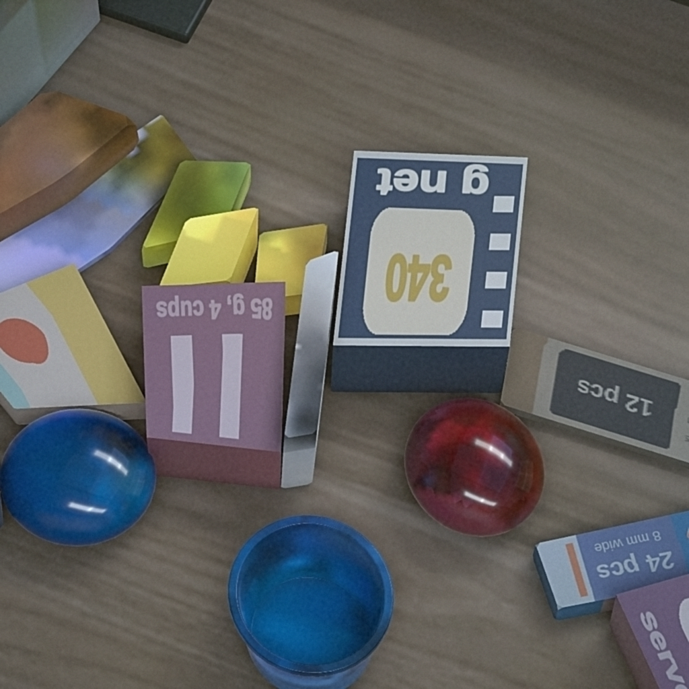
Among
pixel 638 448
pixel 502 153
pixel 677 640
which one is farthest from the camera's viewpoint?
pixel 502 153

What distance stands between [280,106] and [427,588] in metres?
0.259

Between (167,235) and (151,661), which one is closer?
(151,661)

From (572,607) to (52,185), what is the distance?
310 mm

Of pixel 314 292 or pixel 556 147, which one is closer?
pixel 314 292

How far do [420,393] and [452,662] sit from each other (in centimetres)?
13.0

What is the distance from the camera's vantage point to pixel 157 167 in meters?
1.135

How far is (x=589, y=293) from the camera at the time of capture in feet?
3.658

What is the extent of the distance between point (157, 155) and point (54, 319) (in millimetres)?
109

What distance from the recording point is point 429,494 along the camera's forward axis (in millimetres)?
1036

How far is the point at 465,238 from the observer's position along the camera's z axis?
107.4 centimetres

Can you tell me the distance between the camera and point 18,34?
1.105 meters

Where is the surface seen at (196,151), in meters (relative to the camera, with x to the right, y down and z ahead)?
(-0.071, -0.093, 1.146)

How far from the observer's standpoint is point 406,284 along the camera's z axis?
3.486 feet

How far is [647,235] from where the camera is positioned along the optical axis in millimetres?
1130

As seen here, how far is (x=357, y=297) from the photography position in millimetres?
1059

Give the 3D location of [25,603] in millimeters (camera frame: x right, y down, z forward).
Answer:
(-139, 113, 1037)
